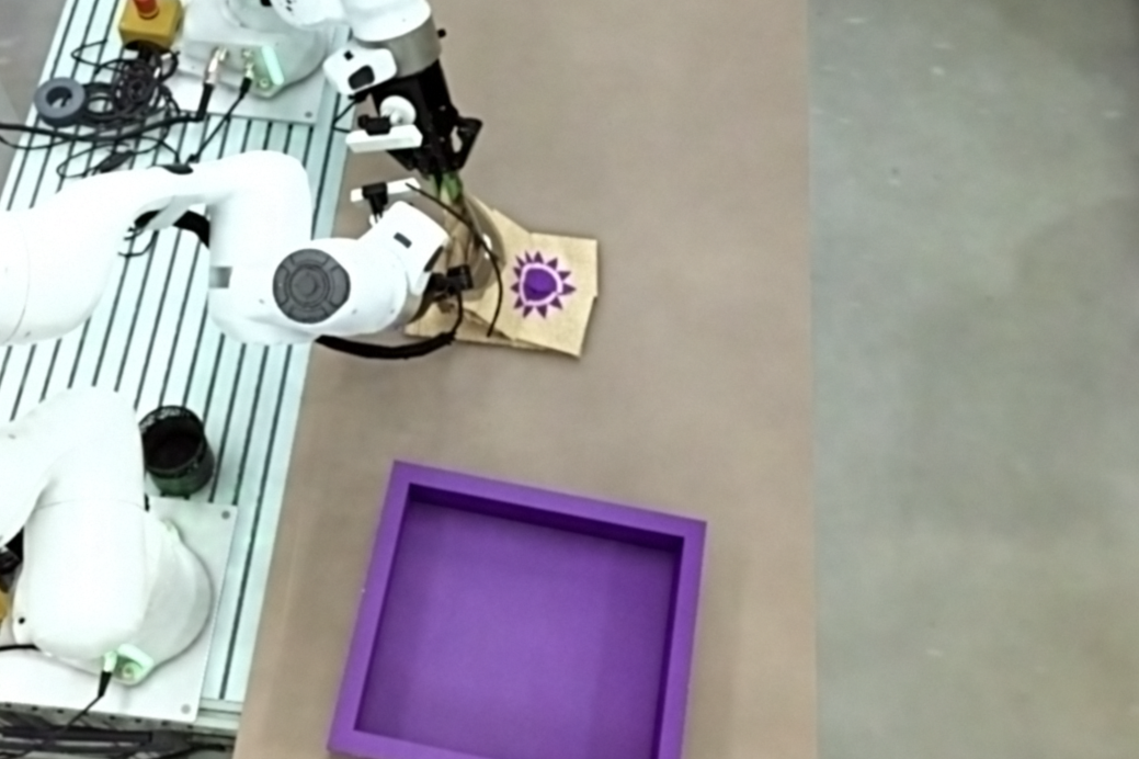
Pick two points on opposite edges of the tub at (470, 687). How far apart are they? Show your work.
True size ≈ 34.7 cm
Edges: (360, 602), (690, 672)
Size in pixels = √((690 − 360)² + (672 − 602)²) = 337 px
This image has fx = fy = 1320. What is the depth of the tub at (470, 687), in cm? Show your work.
Depth = focal length × true size / size in pixels = 1320 × 34.7 / 337 = 135.9 cm
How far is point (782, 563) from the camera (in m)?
1.479
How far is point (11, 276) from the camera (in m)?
1.033
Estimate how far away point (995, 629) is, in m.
2.304
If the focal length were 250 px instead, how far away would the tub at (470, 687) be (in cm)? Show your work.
Depth = focal length × true size / size in pixels = 250 × 34.7 / 337 = 25.7 cm
